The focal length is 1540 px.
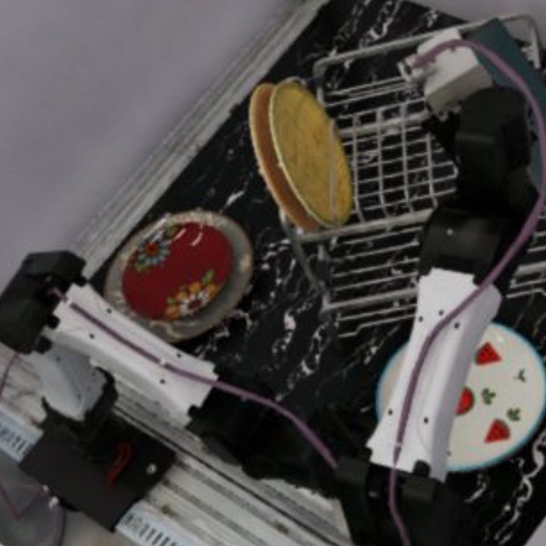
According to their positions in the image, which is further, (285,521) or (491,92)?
(285,521)

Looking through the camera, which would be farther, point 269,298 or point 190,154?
point 190,154

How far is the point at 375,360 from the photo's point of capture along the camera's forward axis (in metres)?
1.93

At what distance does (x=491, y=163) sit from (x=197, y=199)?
35.68 inches

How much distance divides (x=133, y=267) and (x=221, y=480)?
0.36 m

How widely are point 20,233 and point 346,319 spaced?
0.52 meters

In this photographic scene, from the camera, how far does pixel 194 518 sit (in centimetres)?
188.3

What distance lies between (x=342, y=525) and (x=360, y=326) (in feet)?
1.12

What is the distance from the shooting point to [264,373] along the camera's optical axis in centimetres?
197.3

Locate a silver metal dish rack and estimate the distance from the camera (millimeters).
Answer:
(324,280), 1920 millimeters

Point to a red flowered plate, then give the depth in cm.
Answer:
(162, 294), 208.1 cm

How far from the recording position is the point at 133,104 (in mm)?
2241

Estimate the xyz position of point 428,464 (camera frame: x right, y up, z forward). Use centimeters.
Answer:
(12.9, -15.9, 127.4)

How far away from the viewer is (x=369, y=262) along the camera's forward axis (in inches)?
79.60

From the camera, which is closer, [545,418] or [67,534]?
[545,418]

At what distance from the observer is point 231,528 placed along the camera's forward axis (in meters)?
1.87

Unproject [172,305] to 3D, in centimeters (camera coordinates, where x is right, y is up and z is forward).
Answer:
(-13.4, -4.3, 206.3)

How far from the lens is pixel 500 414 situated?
1.81 meters

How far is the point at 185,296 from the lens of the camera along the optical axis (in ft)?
6.78
